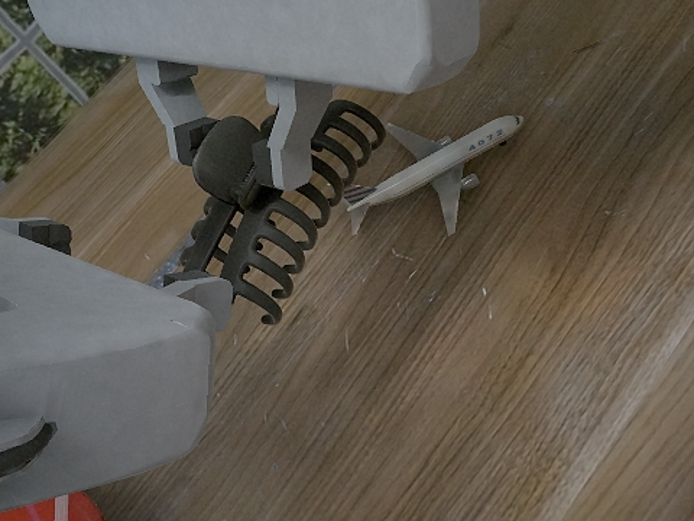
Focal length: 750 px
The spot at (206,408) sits 7.1 inches from the camera.
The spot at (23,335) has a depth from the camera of 6.0 inches.
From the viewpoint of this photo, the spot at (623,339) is 17.2 inches away.
